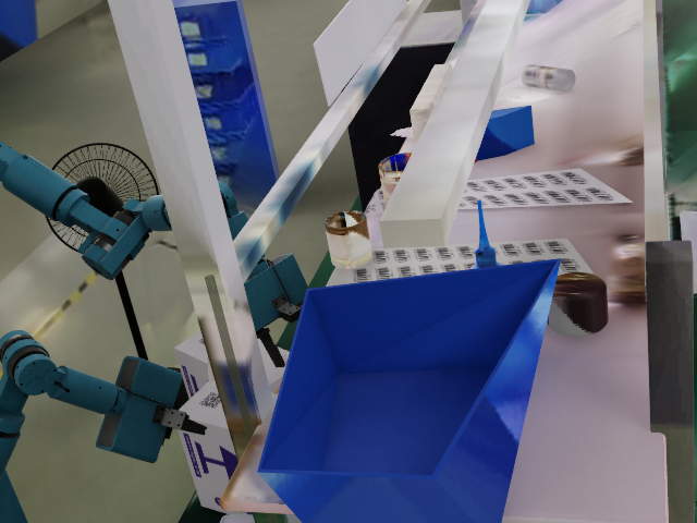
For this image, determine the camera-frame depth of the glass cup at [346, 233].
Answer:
roughly 1.32 metres
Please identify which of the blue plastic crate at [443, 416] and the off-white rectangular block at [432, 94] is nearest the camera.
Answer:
the blue plastic crate
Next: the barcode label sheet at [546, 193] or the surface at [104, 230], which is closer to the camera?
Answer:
the barcode label sheet at [546, 193]
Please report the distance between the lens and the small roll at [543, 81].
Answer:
roughly 1.82 metres
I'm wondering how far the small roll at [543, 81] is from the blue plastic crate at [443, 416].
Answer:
roughly 0.97 metres
